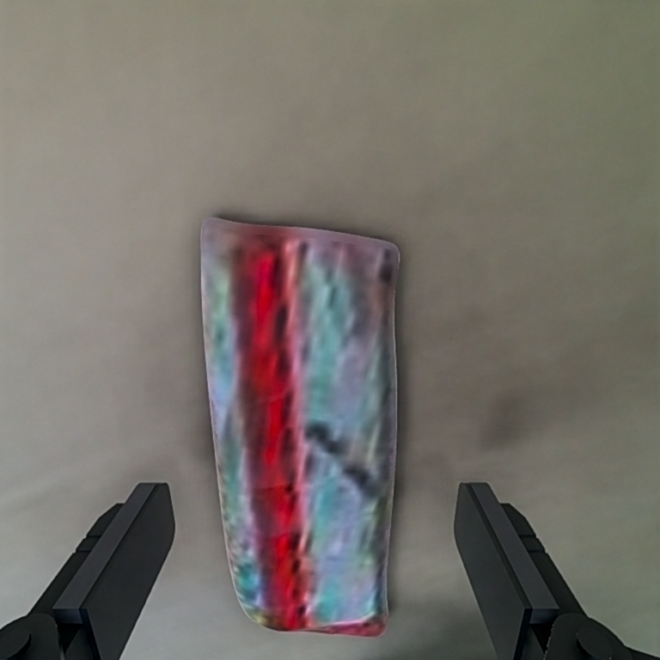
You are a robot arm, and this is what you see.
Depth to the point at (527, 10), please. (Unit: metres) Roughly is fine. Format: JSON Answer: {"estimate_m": 0.09}
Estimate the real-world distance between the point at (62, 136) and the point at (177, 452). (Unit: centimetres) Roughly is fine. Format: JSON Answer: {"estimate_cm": 10}
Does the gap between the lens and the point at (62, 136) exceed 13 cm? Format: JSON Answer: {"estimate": false}
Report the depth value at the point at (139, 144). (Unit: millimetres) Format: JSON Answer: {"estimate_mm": 97}
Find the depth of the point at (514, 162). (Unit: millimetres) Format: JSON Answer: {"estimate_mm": 99}
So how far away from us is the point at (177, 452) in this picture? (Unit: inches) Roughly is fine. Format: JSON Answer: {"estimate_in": 5}
